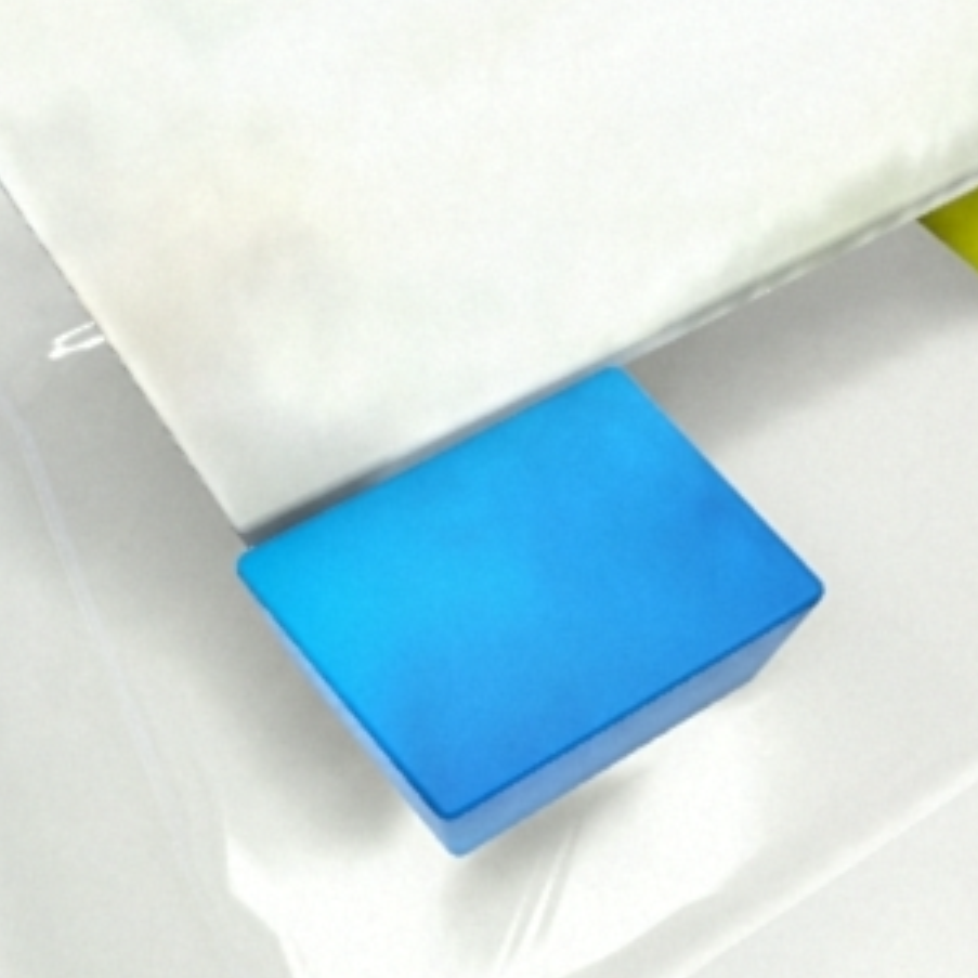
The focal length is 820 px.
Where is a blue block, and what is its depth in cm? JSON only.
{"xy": [547, 557], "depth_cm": 9.8}
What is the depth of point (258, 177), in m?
0.090
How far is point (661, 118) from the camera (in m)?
0.103
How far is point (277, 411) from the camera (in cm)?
9.7
